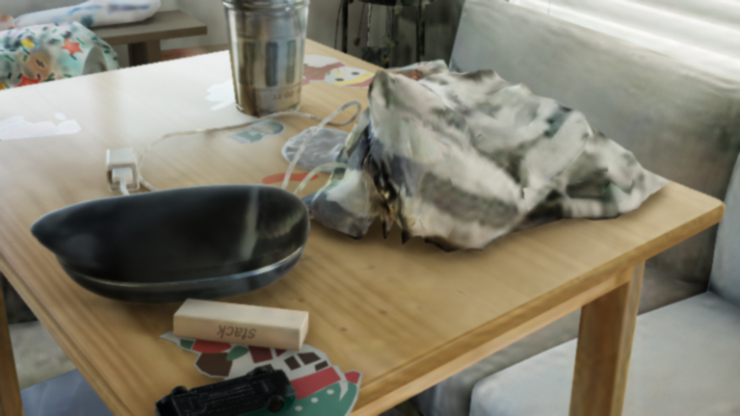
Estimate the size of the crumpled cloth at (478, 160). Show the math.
Actual size ≈ 24.4 cm
Edges: (336, 160), (636, 160)
Apparent size = 636 - 336 = 300 px
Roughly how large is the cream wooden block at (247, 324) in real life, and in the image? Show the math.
Actual size ≈ 7.8 cm
Edges: (173, 316), (307, 331)
Apparent size = √((307 - 173)² + (331 - 316)²) = 135 px
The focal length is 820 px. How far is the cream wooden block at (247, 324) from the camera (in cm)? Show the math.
Depth = focal length · actual size / apparent size = 820 · 7.8 / 135 = 47.4 cm
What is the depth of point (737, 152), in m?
1.501
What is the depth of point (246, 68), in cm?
79.2
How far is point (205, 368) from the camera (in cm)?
45.9
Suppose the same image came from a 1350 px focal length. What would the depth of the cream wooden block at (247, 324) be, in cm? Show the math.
Depth = focal length · actual size / apparent size = 1350 · 7.8 / 135 = 78.0 cm
